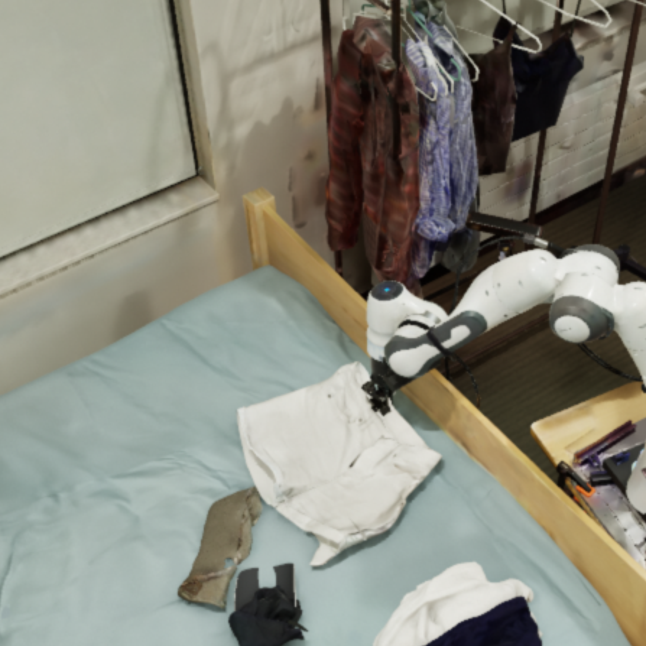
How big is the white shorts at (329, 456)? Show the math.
True size: about 36.8 cm
Edges: (266, 502), (395, 410)
Apparent size = sqrt((395 - 266)^2 + (502 - 410)^2) = 158 px
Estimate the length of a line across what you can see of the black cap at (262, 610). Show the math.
True size: about 15.1 cm
Edges: (228, 617), (300, 603)
Apparent size = sqrt((300 - 228)^2 + (617 - 603)^2) = 73 px
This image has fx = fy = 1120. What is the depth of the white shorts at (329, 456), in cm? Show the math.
Depth = focal length * true size / apparent size = 1120 * 36.8 / 158 = 260.9 cm
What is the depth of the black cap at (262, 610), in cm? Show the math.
Depth = focal length * true size / apparent size = 1120 * 15.1 / 73 = 231.7 cm
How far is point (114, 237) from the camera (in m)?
3.134
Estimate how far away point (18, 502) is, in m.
2.512
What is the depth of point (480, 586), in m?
2.255
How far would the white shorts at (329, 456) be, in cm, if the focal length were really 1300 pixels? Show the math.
Depth = focal length * true size / apparent size = 1300 * 36.8 / 158 = 302.8 cm
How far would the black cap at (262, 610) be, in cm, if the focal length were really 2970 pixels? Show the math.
Depth = focal length * true size / apparent size = 2970 * 15.1 / 73 = 614.3 cm
